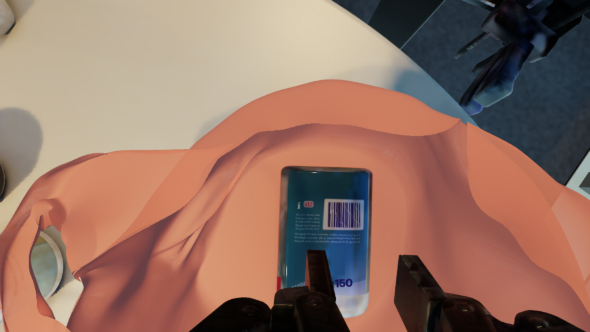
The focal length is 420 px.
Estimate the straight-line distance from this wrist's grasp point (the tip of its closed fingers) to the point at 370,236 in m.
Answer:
0.104

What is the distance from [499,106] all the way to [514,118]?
64 mm

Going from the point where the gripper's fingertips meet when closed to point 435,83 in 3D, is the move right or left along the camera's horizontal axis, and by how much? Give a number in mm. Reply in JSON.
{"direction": "right", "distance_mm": 75}

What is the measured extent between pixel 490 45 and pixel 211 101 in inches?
52.02

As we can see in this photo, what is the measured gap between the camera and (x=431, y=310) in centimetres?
12.9

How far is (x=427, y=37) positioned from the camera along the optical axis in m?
1.369

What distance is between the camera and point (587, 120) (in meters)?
1.372

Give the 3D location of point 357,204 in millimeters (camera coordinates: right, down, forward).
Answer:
(38, 24, 261)

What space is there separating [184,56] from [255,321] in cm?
23.4

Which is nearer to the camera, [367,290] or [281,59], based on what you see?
[367,290]

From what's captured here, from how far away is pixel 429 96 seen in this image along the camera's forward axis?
30.4 centimetres

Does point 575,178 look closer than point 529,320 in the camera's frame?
No

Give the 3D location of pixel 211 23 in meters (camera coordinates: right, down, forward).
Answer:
(-0.059, -0.101, 0.299)

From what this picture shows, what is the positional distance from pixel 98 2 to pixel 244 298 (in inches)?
10.43

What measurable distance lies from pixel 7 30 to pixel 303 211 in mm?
240

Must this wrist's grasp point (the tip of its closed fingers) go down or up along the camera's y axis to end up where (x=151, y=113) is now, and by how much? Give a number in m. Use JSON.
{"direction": "up", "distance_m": 0.080}

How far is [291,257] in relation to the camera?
0.847 ft

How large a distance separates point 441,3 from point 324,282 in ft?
1.847

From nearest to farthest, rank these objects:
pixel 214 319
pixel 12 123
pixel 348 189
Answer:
1. pixel 214 319
2. pixel 348 189
3. pixel 12 123

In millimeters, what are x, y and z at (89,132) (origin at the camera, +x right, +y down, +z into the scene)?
(-144, -24, 297)

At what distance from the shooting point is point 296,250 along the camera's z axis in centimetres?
25.8

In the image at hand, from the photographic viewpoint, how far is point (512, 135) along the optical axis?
136.7cm

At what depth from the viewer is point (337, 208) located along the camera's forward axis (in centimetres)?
26.0

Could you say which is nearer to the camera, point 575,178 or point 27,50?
point 27,50

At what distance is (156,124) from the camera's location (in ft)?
0.979

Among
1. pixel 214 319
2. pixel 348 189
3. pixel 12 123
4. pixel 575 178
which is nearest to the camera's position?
pixel 214 319

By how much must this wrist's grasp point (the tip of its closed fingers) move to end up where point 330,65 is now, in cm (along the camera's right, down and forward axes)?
(0.0, -11.4, 13.5)
